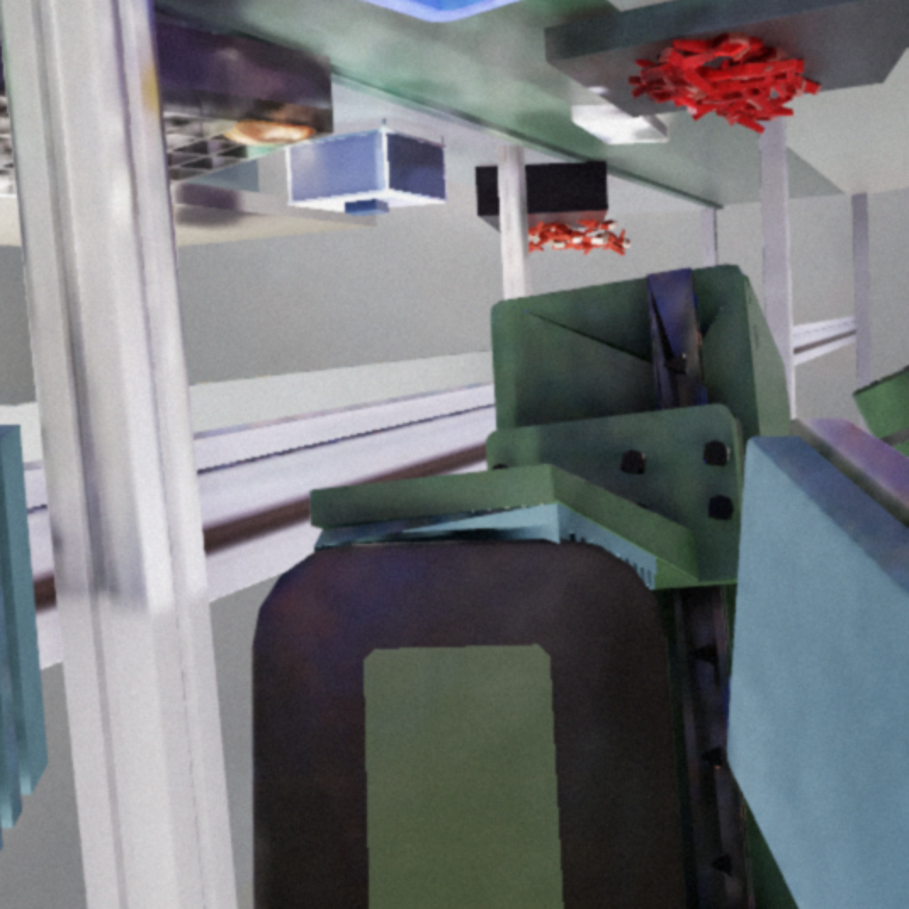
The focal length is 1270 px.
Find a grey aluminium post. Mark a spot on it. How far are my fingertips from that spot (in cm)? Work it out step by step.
Where the fingertips would meet: at (374, 601), depth ≈ 8.3 cm
Grey aluminium post: at (131, 604), depth ≈ 48.9 cm
Ahead = object depth - fingertip depth = 48.9 - 8.3 = 40.6 cm
Right of the fingertips ≈ -9.1 cm
Down from the fingertips ≈ 5.6 cm
Distance = √(ahead² + right² + down²) = √(40.6² + (-9.1)² + 5.6²) = 42.0 cm
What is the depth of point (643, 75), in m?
1.439
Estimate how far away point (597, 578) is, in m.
0.111
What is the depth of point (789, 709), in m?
0.070
